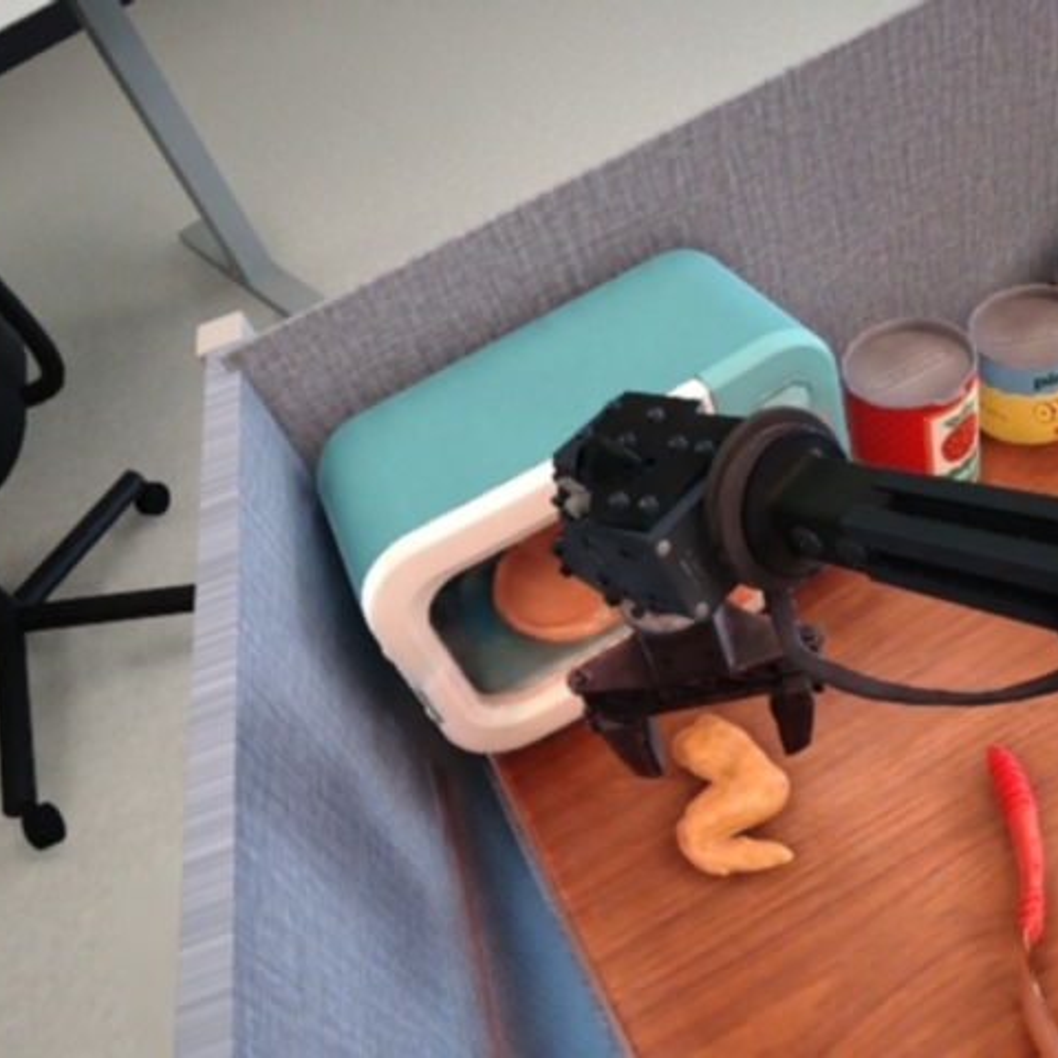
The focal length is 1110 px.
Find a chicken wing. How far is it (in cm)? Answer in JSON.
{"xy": [719, 743], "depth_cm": 49.5}
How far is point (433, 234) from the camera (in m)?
2.221
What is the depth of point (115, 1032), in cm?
125.5
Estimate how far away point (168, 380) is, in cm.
211.0
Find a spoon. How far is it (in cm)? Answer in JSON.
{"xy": [1015, 792], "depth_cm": 44.9}
